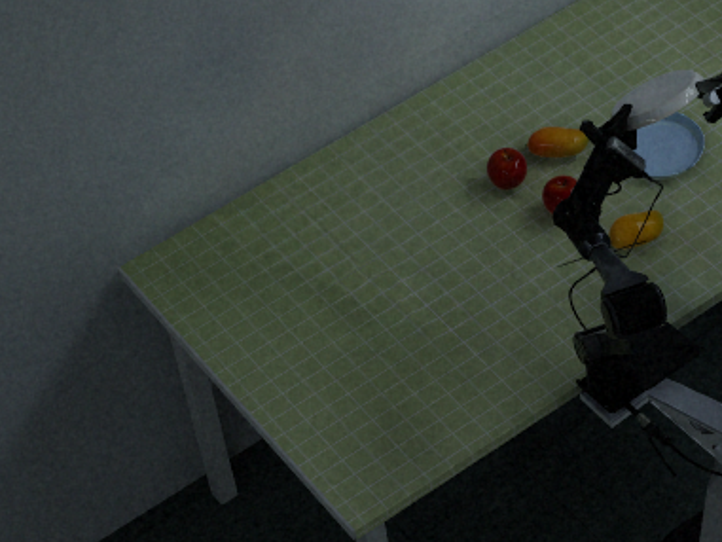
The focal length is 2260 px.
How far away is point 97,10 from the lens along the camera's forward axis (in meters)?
3.996

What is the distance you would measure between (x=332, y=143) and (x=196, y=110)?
1.291 feet

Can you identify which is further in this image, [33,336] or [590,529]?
[590,529]

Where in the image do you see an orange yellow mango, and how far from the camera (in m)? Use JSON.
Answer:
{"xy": [541, 143], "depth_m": 4.467}

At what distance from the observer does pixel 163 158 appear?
432.8 cm

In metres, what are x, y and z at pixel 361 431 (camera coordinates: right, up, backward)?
(0.000, -0.290, -4.114)

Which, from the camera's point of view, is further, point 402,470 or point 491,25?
point 491,25

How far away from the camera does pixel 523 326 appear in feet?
13.887

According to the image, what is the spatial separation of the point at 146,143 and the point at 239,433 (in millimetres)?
955

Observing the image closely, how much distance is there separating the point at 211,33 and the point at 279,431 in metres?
0.748

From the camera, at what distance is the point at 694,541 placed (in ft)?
14.985

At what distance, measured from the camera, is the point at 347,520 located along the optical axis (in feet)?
13.087

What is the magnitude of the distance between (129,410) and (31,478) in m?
0.246

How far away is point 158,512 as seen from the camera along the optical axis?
4.967 metres

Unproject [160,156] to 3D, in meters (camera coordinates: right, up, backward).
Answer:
(-0.383, 0.219, -4.319)

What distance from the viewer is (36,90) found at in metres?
4.024

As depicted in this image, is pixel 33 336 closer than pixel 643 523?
Yes

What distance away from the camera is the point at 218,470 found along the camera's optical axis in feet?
15.998
